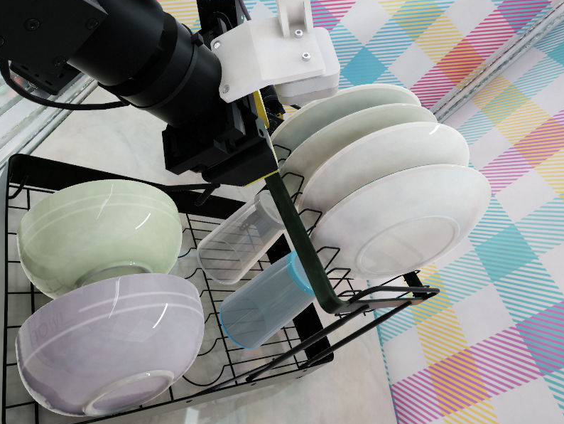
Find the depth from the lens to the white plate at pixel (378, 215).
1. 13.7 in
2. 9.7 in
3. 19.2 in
1
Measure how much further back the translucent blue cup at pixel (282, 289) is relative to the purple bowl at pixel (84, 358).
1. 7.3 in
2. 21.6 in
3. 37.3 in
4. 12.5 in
1
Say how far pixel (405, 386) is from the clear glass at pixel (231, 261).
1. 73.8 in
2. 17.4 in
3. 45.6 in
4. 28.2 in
2
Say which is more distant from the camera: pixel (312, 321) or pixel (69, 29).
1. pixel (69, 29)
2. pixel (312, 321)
2
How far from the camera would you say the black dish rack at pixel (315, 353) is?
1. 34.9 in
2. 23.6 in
2
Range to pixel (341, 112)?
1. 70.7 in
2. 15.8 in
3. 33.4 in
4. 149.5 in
2
